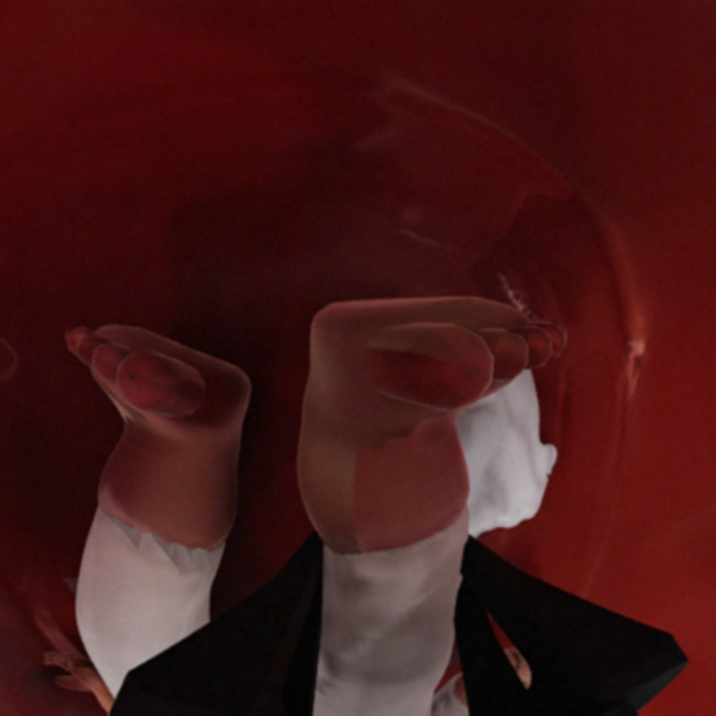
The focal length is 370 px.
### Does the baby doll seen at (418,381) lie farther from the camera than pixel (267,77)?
No.

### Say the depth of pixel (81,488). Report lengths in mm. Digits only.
113

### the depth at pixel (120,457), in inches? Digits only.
3.4

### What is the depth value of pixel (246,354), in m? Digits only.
0.124

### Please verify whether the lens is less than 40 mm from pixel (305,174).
No.

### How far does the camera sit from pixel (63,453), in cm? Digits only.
10.9

